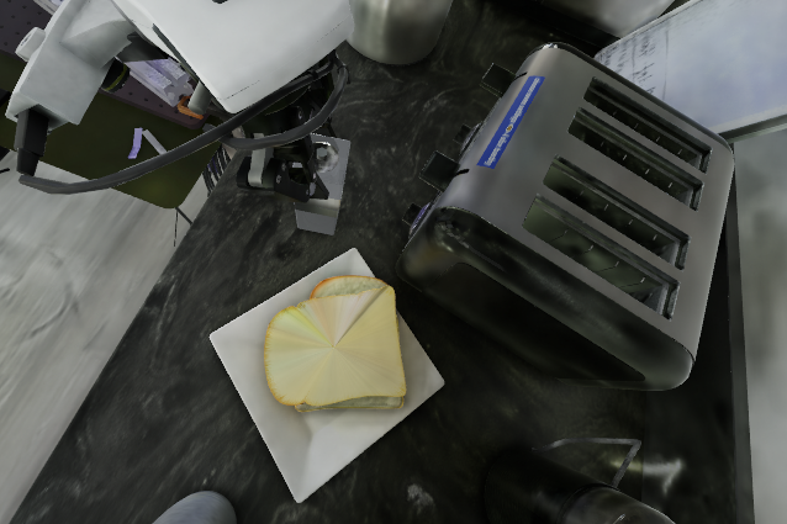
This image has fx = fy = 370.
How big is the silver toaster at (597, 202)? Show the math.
True span ≈ 29.8 cm
Edge pixels: (508, 349), (660, 100)
Span in the image = √((660 - 508)² + (349 - 100)²) = 292 px
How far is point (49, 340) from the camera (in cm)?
109.8
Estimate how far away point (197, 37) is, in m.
0.133
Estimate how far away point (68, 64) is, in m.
0.183
